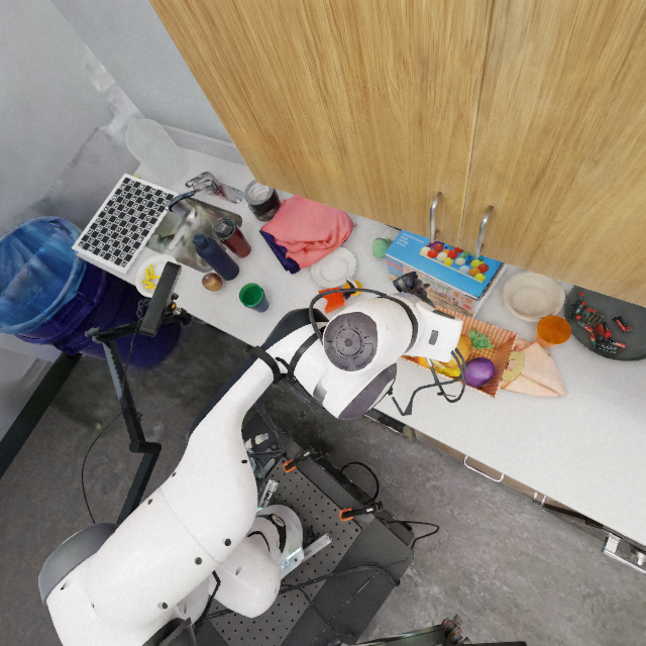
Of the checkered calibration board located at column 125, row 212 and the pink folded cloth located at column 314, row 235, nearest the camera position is the pink folded cloth.
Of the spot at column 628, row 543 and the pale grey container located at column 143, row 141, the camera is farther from the pale grey container located at column 143, row 141.
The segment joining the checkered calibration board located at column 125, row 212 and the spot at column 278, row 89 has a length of 132cm.
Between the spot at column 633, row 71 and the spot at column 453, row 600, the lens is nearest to the spot at column 633, row 71.
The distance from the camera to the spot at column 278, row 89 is 56cm.
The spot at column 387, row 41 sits 41cm from the camera.
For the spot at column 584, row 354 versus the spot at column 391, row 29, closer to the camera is the spot at column 391, row 29.
